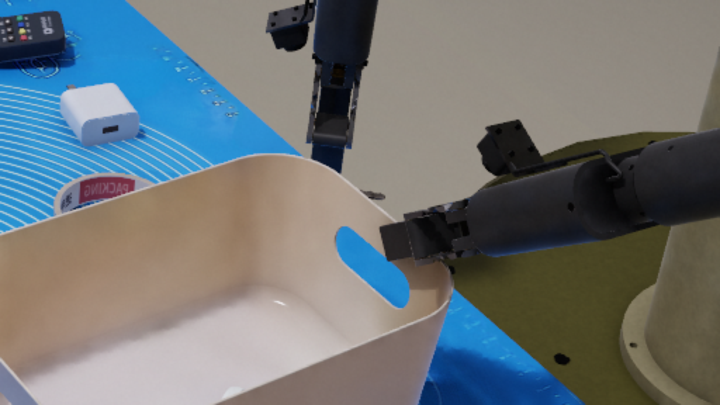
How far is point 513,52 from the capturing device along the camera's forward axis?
2523 mm

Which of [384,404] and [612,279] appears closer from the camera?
[384,404]

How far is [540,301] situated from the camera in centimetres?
148.3

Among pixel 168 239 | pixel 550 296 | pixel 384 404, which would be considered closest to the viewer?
pixel 384 404

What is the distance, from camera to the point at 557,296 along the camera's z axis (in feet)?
4.894

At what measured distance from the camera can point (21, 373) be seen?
1.208m

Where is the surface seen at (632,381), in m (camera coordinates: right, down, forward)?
(0.206, 0.135, 1.414)

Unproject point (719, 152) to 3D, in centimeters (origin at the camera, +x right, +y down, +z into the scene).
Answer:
(18.5, -2.6, 96.3)

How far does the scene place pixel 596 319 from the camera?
1.472 metres

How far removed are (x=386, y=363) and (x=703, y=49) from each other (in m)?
1.568

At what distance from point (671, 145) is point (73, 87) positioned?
2.024ft

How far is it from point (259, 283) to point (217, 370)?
0.290 ft

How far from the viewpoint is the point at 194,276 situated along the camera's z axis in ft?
4.167

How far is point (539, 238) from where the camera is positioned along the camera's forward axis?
3.418 ft

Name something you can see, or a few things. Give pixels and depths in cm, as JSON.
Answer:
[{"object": "white charger", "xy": [94, 113], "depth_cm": 143.5}, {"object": "black remote control", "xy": [17, 33], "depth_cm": 152.0}]

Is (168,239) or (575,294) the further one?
(575,294)

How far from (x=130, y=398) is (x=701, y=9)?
166.9 centimetres

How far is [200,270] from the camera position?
1271mm
